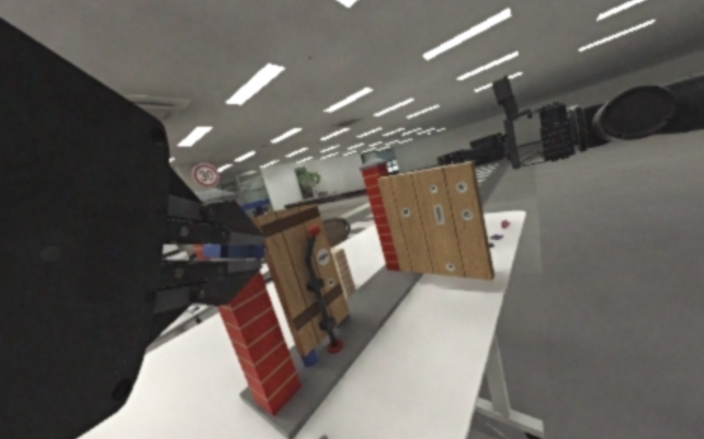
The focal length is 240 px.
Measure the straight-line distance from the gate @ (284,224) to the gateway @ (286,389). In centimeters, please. 19.3
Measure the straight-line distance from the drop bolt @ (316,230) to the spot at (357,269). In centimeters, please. 34.1
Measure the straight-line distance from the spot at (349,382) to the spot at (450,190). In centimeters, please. 29.8
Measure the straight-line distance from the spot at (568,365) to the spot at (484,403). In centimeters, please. 47.7
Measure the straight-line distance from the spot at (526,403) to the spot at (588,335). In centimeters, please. 53.5
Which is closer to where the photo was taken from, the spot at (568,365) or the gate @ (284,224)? gate @ (284,224)
